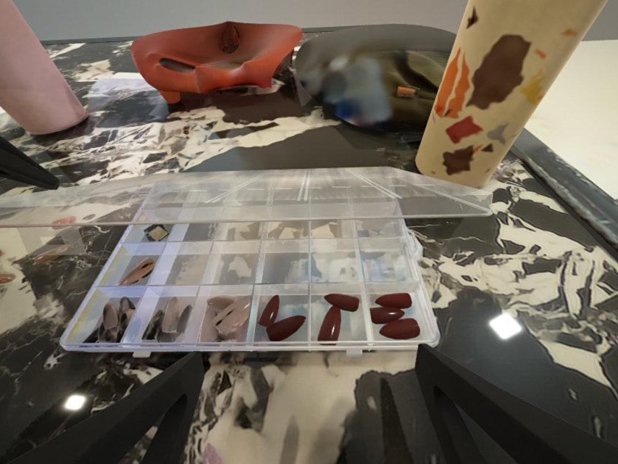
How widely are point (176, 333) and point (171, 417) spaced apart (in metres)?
0.06

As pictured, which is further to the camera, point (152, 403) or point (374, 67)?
point (374, 67)

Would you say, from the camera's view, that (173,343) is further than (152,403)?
Yes

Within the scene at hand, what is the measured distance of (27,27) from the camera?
0.856ft

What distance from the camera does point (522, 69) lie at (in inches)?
5.56

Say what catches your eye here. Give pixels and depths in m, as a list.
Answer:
- rust-red container [198, 51]: 0.377 m
- false nail [156, 328]: 0.144 m
- pink cup [30, 73]: 0.266 m
- clear compartment box [305, 245]: 0.173 m

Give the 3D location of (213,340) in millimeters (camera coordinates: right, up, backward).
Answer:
(-54, -61, -139)

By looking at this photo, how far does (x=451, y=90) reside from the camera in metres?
0.17

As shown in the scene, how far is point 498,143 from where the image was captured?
0.583 ft

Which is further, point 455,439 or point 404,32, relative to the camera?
point 404,32

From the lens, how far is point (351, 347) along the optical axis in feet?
0.41

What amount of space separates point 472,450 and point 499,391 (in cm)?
2.8

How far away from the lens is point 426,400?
9.4 cm

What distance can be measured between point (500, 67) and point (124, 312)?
0.875 ft

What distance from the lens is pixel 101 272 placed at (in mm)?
156

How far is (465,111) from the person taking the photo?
0.17 metres

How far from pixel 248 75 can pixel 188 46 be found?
0.14 m

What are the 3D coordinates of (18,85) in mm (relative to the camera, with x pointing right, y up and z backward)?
(-310, 156, -264)
